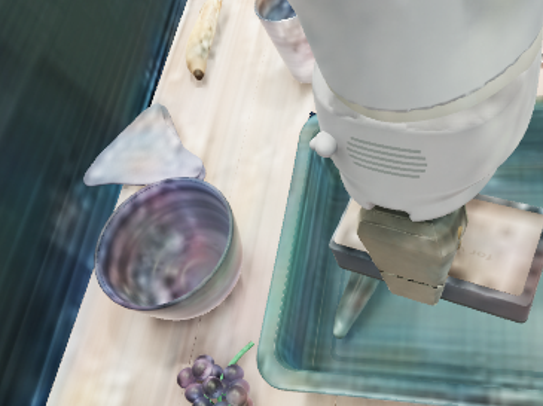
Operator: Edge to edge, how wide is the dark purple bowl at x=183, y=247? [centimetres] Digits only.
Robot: 14.1
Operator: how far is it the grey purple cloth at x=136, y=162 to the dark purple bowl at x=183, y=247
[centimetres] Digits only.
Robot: 15.5
